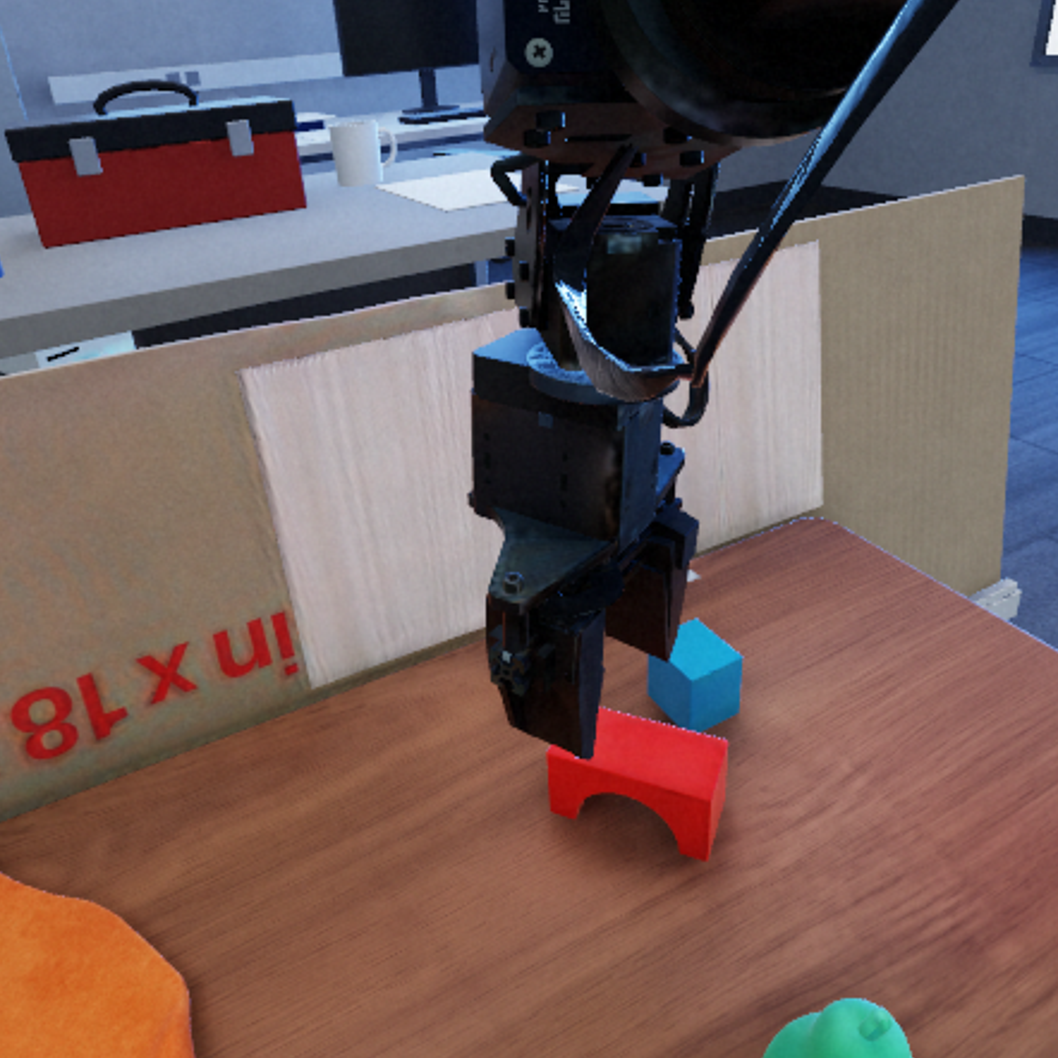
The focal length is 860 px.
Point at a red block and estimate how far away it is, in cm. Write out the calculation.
Position in the image: (678, 776)
Edge pixels: (545, 754), (722, 802)
Apparent size = sqrt((722 - 545)**2 + (802 - 754)**2) = 183 px
Physical size ~ 6.2 cm
Distance = focal length * physical size / apparent size = 860 * 6.2 / 183 = 29.1 cm
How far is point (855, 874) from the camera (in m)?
0.284
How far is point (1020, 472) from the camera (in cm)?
188.4
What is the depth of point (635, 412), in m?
0.213
